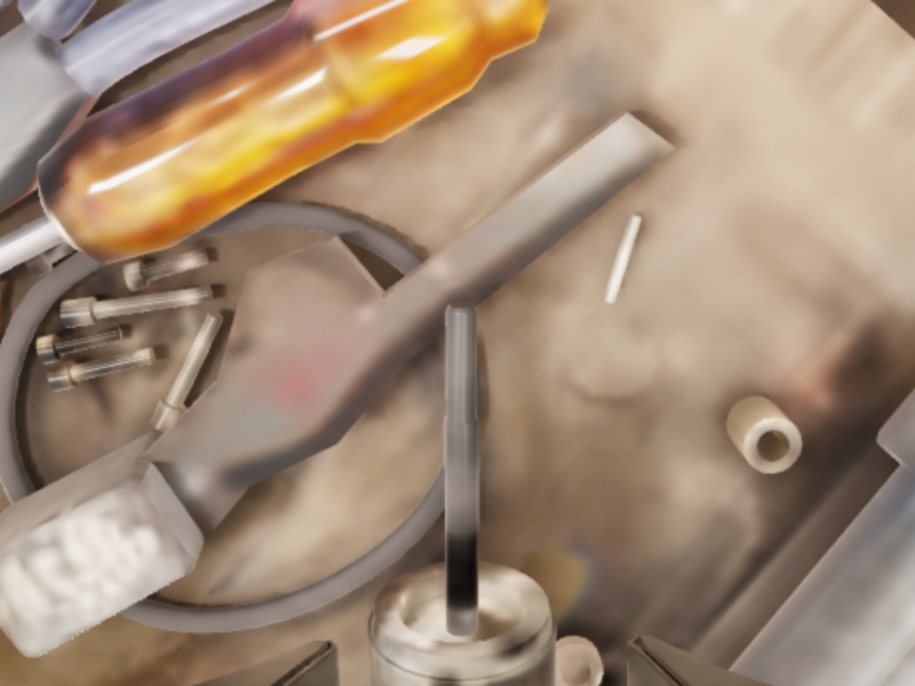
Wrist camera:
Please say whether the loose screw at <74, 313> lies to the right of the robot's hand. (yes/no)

No.

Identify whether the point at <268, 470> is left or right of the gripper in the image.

Compared with the jaws, the point at <268, 470> is off to the left.

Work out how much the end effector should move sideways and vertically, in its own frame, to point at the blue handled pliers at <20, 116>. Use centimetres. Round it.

The sideways and vertical offset from the gripper's axis to the blue handled pliers at <20, 116> is 9 cm to the left and 11 cm up.

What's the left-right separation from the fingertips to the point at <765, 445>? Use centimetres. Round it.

The left/right gap between the gripper fingers and the point at <765, 445> measures 6 cm to the right.

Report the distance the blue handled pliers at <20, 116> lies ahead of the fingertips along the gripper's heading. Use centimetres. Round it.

For the fingertips to be even with the blue handled pliers at <20, 116>, the arm must advance 2 cm.

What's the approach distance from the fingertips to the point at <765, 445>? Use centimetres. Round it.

The forward distance from the fingertips along the tool axis to the point at <765, 445> is 3 cm.

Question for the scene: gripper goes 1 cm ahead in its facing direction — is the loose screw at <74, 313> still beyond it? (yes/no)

Yes.

